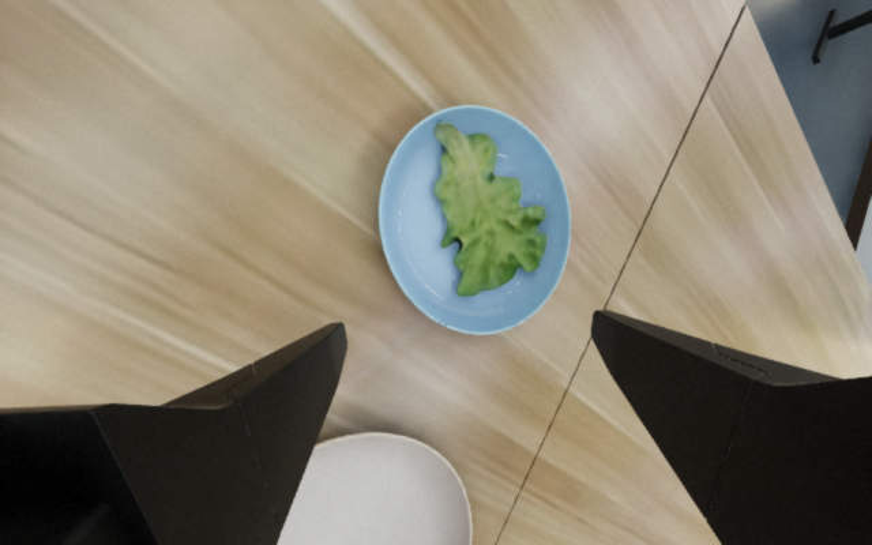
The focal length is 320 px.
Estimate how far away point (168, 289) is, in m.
0.207
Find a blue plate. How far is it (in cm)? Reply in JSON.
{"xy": [424, 275], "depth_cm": 28.0}
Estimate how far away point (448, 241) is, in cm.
28.2
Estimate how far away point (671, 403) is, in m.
0.077
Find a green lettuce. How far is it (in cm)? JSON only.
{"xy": [493, 215], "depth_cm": 29.4}
